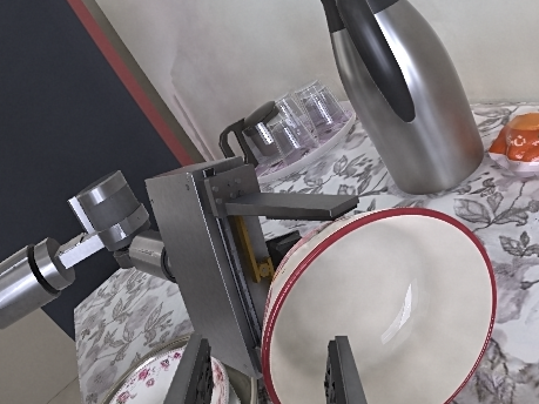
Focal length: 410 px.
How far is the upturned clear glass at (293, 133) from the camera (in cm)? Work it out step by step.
Actual size ≈ 6.8 cm
Opposite edges: (274, 145), (306, 126)
Size in the image = √((306 − 274)² + (145 − 126)²) = 37 px
Depth = focal length × actual size ÷ size in the image = 410 × 6.8 ÷ 37 = 75.4 cm
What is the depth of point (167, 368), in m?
0.402
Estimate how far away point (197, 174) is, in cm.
26.3
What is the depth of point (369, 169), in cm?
59.2
